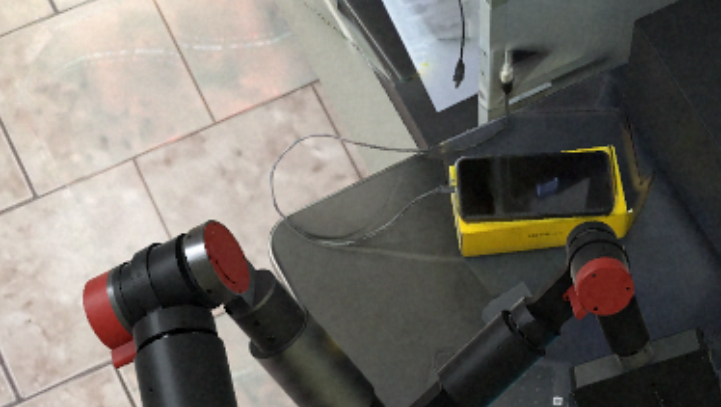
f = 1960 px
The depth of the spot at (16, 95) minus the depth of the spot at (540, 134) comes out to 2.9 feet.
The distance between the lens and the spot at (594, 336) is 7.4 feet.
The spot at (446, 45) sits deeper in the scene than the black phone at (519, 178), by 1.2 feet.
Relative to the camera, the spot at (241, 87) sits at a depth of 10.7 feet.
Along the camera's viewing axis, the spot at (438, 174) is 7.8 feet out.
The distance of the spot at (540, 134) from the black phone at (519, 178) is about 0.4 feet.
